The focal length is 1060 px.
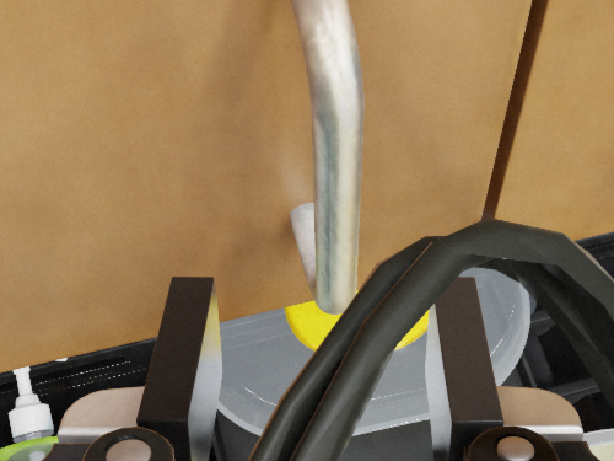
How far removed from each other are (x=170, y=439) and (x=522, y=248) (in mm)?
72

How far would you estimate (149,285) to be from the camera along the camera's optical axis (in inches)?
11.33

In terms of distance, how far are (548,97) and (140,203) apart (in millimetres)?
102

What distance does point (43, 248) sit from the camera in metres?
0.26

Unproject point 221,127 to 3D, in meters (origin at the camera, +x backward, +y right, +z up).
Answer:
(-0.237, -0.019, 0.023)

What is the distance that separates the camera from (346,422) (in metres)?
0.08

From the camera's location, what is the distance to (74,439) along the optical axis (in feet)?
0.49

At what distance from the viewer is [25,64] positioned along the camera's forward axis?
0.20 meters

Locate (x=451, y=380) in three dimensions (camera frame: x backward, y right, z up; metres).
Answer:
(-0.153, 0.021, -0.022)

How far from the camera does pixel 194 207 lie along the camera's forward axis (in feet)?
0.86

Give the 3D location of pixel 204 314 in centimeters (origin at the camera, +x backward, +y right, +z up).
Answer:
(-16.7, -1.6, -1.3)

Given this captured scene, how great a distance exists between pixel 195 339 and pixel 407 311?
0.261ft

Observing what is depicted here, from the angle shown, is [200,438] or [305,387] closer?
[305,387]

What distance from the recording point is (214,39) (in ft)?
0.70

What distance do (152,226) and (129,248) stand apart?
11 millimetres

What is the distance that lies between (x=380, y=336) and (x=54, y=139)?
0.510 ft

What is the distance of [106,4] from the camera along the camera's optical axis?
0.648ft

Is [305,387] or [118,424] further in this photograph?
[118,424]

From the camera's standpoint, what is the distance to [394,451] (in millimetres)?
715

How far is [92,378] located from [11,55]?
0.59 meters
